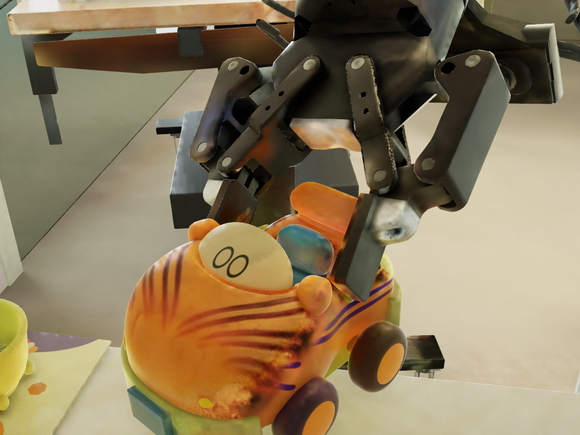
Q: Camera-to-spot at pixel <266, 286> range, in m? Tell me briefly.
A: About 0.253 meters.
Q: I need to know: is the spot at pixel <30, 199> nearer the camera than the spot at pixel <331, 167> is? Answer yes or no.
A: No
Q: Can you tell if the spot at pixel <114, 385> is closer to the camera than the spot at pixel <550, 236>? Answer yes or no.
A: Yes
Q: Report the depth value at the spot at pixel <362, 244>. I need it in m. Tell me briefly.
A: Around 0.265 meters.
